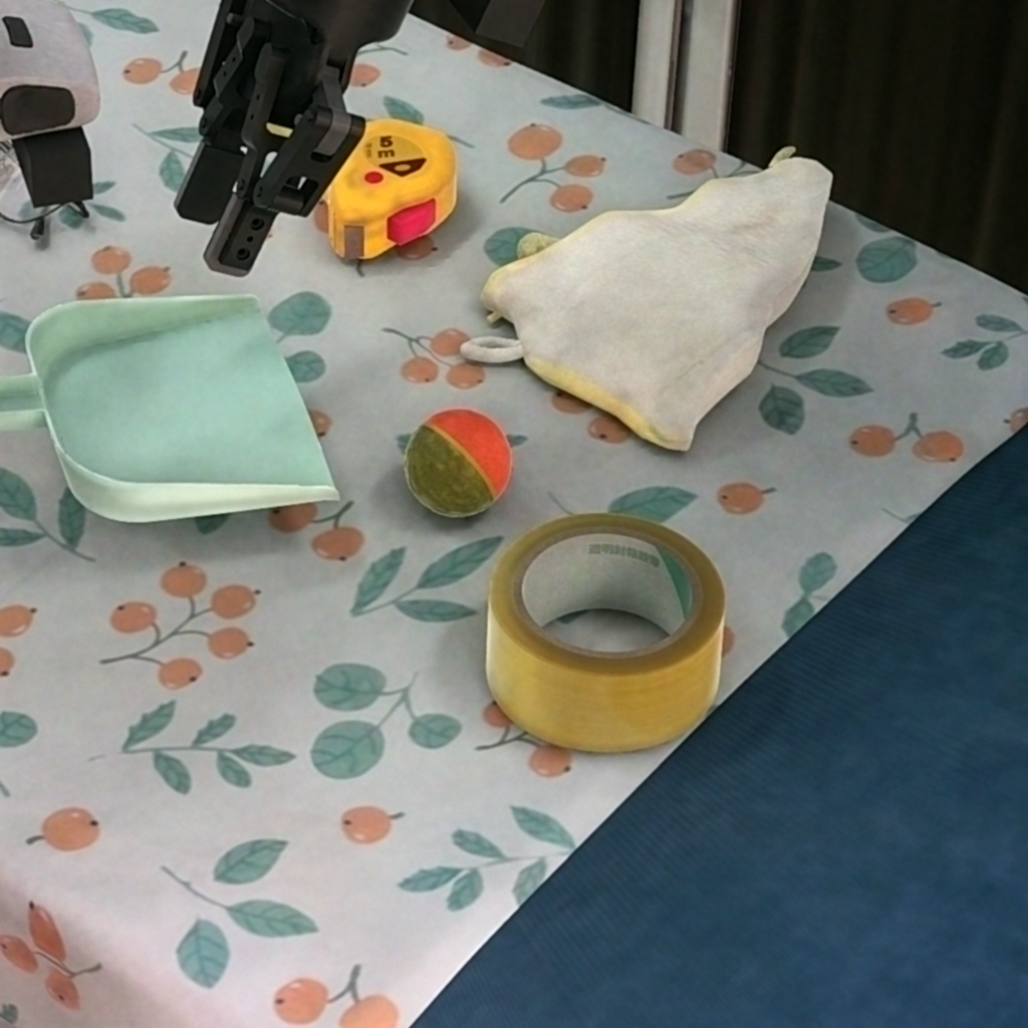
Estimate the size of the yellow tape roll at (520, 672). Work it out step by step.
Real span ≈ 10.0 cm
Edges: (488, 628), (722, 636)
Span in the image = √((722 − 488)² + (636 − 628)²) = 234 px
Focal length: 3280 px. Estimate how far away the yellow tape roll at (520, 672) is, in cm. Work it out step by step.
Depth = focal length × real span / span in the image = 3280 × 10.0 / 234 = 140.2 cm
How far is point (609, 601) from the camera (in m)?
1.470
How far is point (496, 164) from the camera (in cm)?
171.0
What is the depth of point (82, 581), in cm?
147.8
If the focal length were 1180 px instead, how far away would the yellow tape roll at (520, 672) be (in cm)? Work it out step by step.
Depth = focal length × real span / span in the image = 1180 × 10.0 / 234 = 50.4 cm
